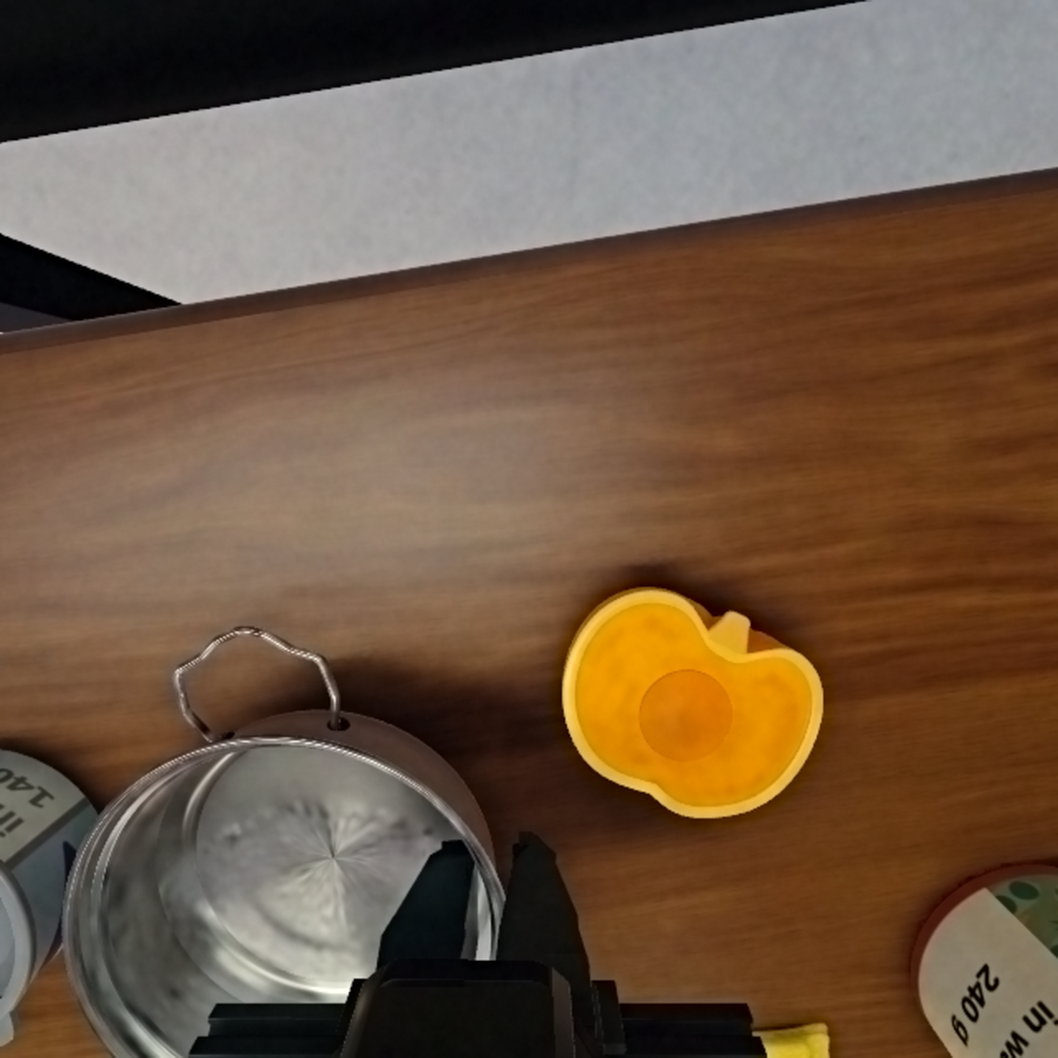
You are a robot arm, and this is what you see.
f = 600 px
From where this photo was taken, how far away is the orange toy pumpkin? Looks like 0.136 meters.
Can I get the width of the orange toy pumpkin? It's about 0.060 meters across.
